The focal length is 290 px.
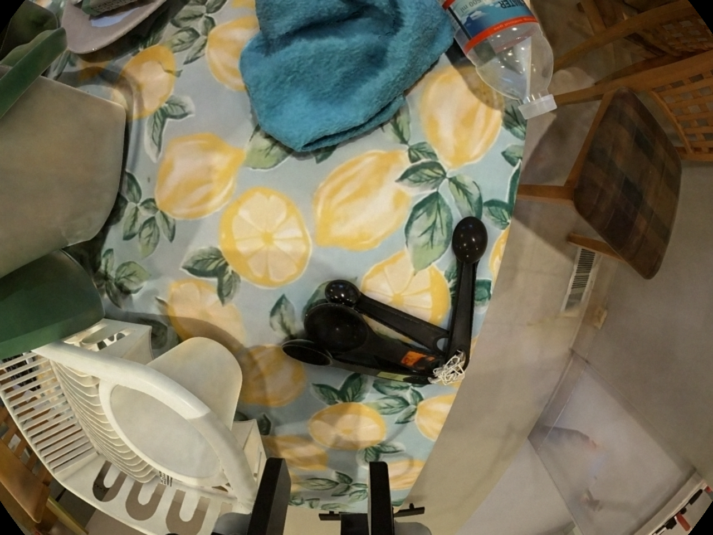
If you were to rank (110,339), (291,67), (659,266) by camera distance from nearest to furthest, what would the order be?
(291,67)
(110,339)
(659,266)

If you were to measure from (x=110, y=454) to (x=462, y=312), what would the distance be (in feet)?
1.79

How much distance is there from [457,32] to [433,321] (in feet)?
0.75

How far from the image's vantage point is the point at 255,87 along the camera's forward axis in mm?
156

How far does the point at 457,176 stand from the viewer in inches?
8.22

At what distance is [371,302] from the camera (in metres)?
0.23

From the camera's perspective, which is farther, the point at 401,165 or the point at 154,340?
the point at 154,340

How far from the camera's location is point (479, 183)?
21.0 cm

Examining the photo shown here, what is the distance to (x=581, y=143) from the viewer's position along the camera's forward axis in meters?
0.87

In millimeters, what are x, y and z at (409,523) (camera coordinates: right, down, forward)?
(17, 82, 68)

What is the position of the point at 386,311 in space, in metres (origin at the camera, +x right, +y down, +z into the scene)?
(0.024, 0.036, 0.236)

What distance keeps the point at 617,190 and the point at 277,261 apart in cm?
74.4

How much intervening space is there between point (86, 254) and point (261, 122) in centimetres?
24.9

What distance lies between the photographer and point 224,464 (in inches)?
5.63

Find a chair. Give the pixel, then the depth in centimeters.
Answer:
[615, 186], 47.9 centimeters

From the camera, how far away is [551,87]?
0.81m

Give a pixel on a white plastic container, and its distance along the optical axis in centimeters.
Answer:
(195, 403), 13.3 centimeters

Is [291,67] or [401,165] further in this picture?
[401,165]

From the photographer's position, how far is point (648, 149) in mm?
445
